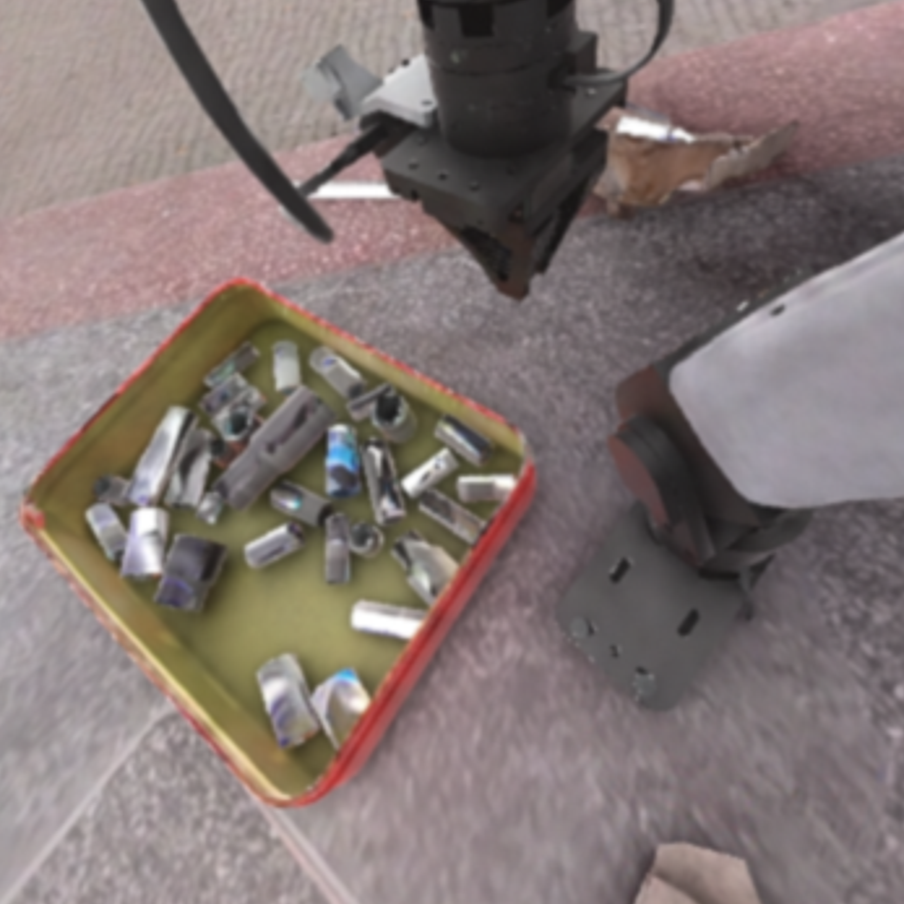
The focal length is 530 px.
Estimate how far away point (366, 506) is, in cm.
35.8
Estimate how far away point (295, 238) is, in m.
0.499
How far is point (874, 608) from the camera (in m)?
0.281
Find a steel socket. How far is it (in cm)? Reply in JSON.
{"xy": [170, 438], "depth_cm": 39.3}
